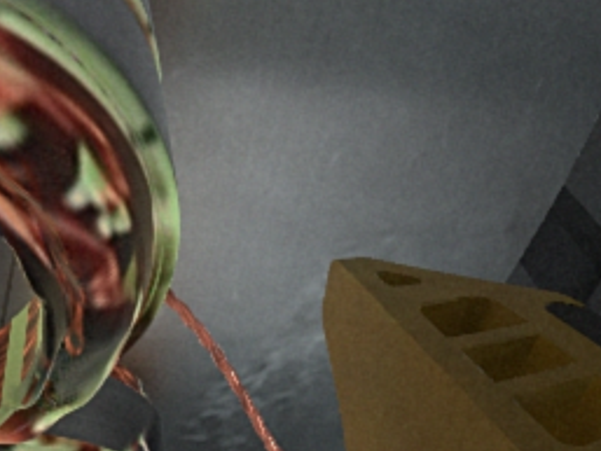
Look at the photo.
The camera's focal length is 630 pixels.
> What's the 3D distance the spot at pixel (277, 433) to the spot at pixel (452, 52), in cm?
22.7 centimeters
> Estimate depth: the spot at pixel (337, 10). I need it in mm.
197 millimeters
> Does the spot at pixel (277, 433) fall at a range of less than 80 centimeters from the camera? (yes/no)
yes
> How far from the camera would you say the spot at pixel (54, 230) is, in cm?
8.0 centimeters
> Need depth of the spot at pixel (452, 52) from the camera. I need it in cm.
21.8 centimeters
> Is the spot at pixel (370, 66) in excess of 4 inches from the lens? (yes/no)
yes
